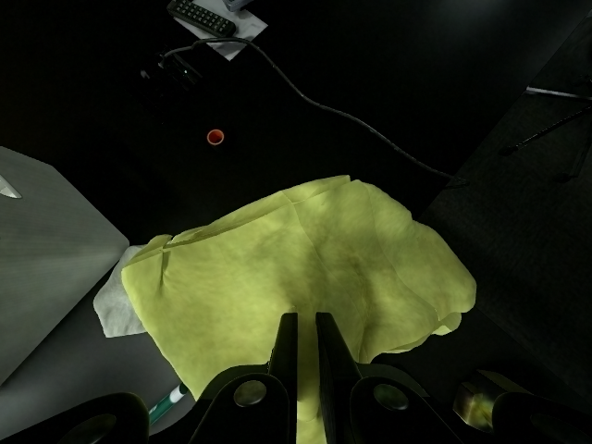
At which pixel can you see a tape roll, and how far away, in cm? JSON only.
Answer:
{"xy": [218, 147], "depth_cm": 35.4}

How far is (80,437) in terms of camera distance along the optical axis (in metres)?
0.020

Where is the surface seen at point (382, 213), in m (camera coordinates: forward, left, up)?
(0.116, -0.057, 0.006)

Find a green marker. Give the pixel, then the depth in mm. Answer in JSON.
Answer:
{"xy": [168, 400], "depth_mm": 286}

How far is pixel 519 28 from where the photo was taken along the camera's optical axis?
0.417 metres

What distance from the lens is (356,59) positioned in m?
0.405

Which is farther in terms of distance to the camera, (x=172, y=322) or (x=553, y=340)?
(x=553, y=340)

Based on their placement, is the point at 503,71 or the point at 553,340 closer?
the point at 503,71

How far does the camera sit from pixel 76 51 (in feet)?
1.344

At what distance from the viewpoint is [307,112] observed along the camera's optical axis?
38.5 cm

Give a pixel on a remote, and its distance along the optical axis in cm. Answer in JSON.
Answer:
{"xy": [201, 21], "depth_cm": 39.9}

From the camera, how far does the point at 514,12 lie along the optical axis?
42.4 cm

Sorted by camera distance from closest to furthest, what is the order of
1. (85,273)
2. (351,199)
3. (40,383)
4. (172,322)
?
1. (172,322)
2. (351,199)
3. (85,273)
4. (40,383)

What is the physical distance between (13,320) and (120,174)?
0.267m

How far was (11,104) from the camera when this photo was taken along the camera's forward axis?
1.277ft

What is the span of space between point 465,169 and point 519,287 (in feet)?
2.495

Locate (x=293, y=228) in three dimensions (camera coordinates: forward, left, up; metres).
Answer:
(0.104, 0.001, -0.004)

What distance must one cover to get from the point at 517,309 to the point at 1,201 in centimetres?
189.3

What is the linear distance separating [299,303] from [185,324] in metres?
0.053

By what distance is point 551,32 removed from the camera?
415mm
